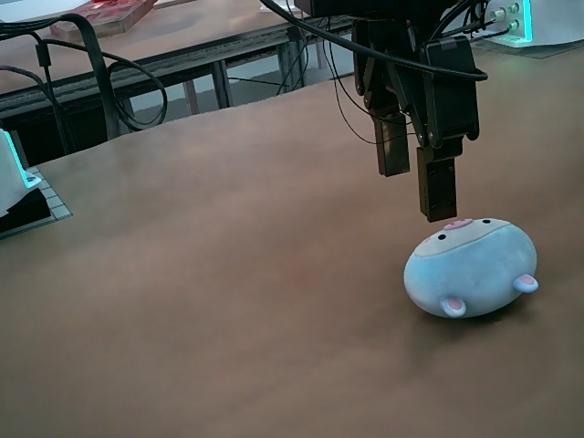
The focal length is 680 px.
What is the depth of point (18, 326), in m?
0.629
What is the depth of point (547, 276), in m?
0.580
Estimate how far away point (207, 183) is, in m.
0.874
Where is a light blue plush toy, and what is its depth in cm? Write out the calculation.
Position in the image: (485, 281)
Edges: (406, 289), (534, 246)
Size in the image = sqrt((534 - 406)^2 + (289 - 246)^2) = 135 px
Physical size: about 10.6 cm
Depth = focal length * physical size / size in the image = 680 * 10.6 / 135 = 53.4 cm
